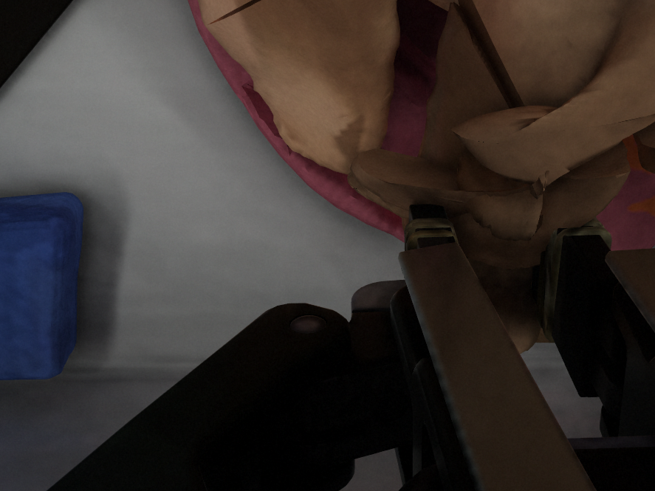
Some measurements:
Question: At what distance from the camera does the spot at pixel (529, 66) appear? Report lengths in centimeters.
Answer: 14.5 centimetres

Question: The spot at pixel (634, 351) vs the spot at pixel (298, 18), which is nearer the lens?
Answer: the spot at pixel (634, 351)

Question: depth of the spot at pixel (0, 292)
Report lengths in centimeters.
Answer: 23.0 centimetres

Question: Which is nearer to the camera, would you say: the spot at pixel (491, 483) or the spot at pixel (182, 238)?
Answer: the spot at pixel (491, 483)

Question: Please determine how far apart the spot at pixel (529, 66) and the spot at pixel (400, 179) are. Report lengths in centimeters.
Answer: 3.4 centimetres

